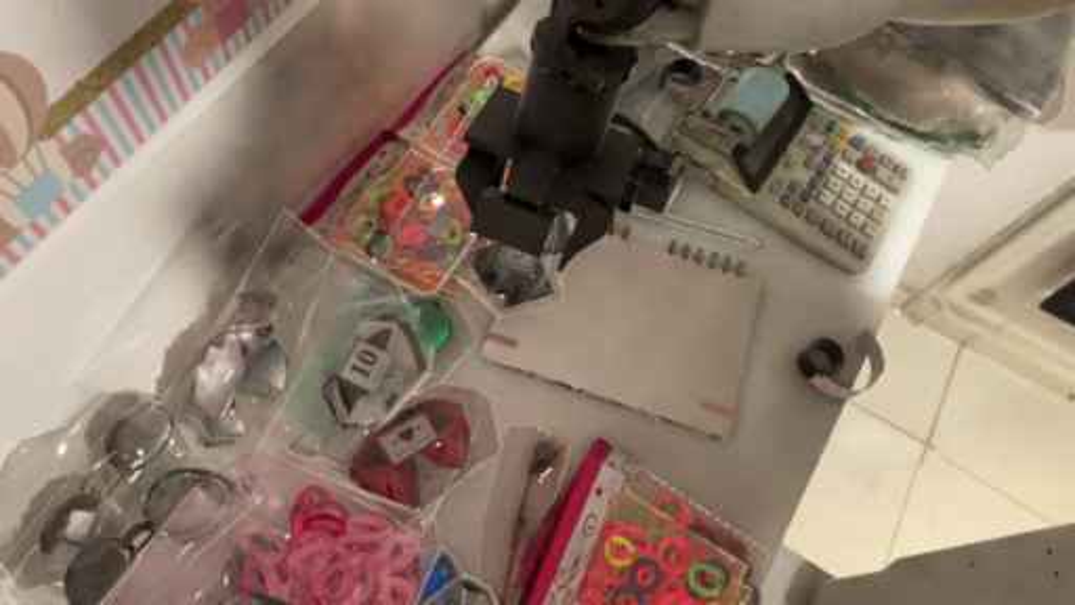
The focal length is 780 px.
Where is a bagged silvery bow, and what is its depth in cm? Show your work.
Location: (211, 383)
Opposite edges: (201, 429), (324, 241)
Size in the image = sqrt((324 - 201)^2 + (429 - 241)^2) = 225 px
Real size: about 15.7 cm
Depth = focal length * real size / size in the image = 780 * 15.7 / 225 = 54.4 cm
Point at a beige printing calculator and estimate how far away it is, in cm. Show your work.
Location: (834, 217)
Opposite edges: (697, 94), (892, 224)
Size in the image = sqrt((892 - 697)^2 + (224 - 94)^2) = 234 px
Real size: about 21.2 cm
Depth = focal length * real size / size in the image = 780 * 21.2 / 234 = 70.7 cm
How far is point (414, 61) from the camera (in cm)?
69.0
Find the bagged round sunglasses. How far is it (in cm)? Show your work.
Location: (70, 496)
Opposite edges: (51, 431), (113, 531)
Size in the image = sqrt((113 - 51)^2 + (531 - 431)^2) = 118 px
Real size: about 7.6 cm
Depth = focal length * real size / size in the image = 780 * 7.6 / 118 = 50.2 cm
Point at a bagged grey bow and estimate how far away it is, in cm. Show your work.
Location: (324, 419)
Opposite edges: (289, 415), (402, 293)
Size in the image = sqrt((402 - 289)^2 + (415 - 293)^2) = 166 px
Real size: about 11.9 cm
Depth = focal length * real size / size in the image = 780 * 11.9 / 166 = 55.9 cm
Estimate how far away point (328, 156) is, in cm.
64.4
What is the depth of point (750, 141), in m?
0.67
